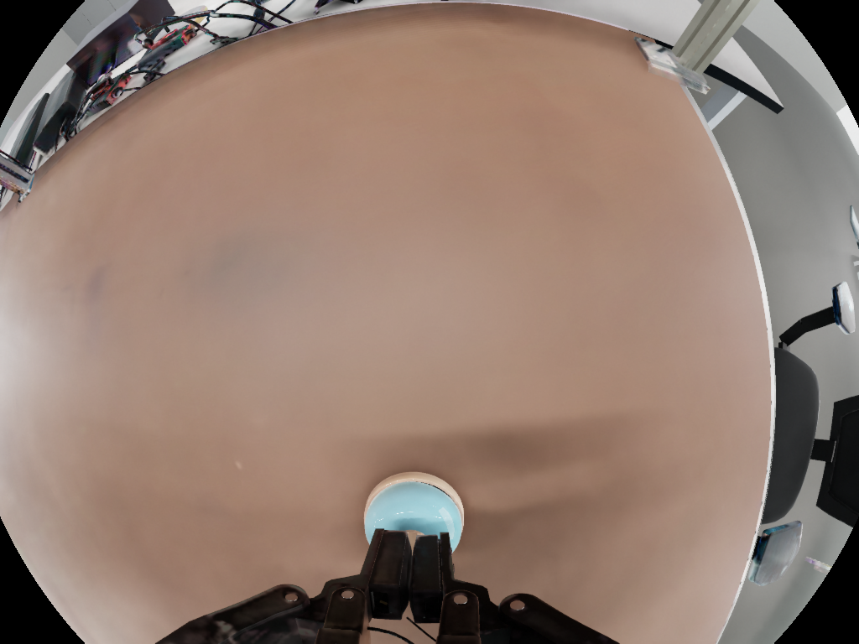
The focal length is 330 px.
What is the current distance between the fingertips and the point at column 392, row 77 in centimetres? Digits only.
35.5
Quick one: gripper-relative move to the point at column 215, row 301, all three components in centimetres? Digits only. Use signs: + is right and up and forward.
(-15.5, 13.7, 6.0)
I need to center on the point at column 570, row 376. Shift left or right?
right
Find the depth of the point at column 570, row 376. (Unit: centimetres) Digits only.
20.2
